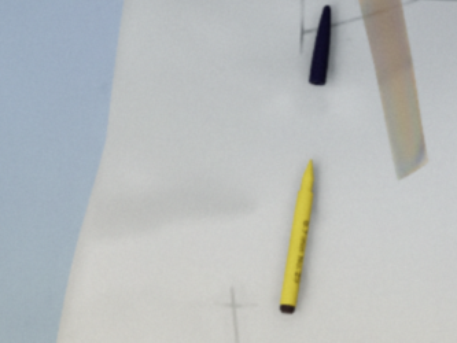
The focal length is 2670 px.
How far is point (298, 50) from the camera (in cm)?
172.2
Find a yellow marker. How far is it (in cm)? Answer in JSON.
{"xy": [288, 294], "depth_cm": 166.6}
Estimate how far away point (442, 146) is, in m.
1.705
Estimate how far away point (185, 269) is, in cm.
168.0
